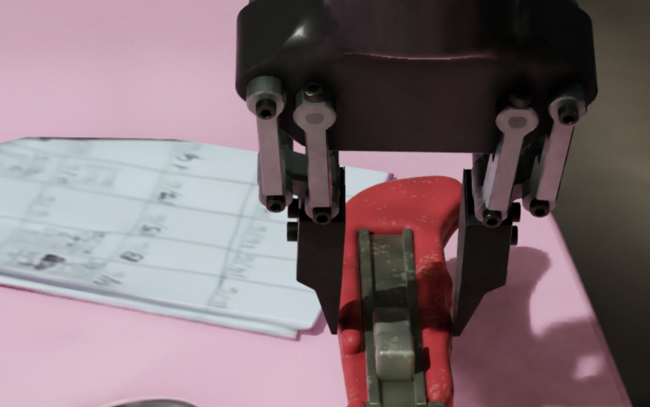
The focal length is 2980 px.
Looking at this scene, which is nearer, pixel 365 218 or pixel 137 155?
pixel 365 218

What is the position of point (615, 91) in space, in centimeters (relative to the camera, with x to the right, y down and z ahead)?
(24.5, -9.4, 251.2)

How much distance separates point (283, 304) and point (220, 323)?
2.1 centimetres

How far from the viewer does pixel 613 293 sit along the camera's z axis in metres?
2.244

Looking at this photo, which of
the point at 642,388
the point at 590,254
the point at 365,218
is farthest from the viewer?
the point at 590,254

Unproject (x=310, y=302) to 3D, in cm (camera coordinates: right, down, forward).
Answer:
(-0.4, 3.1, 93.1)

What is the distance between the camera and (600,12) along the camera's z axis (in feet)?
8.643

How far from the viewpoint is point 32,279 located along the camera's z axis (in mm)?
941

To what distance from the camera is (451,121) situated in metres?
0.773

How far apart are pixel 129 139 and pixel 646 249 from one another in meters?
1.320

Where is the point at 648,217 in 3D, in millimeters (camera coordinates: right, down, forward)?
(254, 11, 2339)

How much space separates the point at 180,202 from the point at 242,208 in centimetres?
2.1

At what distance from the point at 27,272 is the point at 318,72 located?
0.213 metres

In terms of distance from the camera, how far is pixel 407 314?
33.49 inches

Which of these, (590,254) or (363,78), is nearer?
(363,78)

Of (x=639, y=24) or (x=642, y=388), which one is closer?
(x=642, y=388)

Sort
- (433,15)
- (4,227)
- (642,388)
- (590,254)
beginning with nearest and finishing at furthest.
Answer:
(433,15) → (4,227) → (642,388) → (590,254)

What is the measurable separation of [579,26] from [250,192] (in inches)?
9.52

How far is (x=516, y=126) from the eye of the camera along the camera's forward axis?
0.766 meters

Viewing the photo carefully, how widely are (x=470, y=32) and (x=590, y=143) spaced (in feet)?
5.613

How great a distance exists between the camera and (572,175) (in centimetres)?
239.1

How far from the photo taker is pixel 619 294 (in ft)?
7.360

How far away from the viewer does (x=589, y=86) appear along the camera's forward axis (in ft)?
2.504
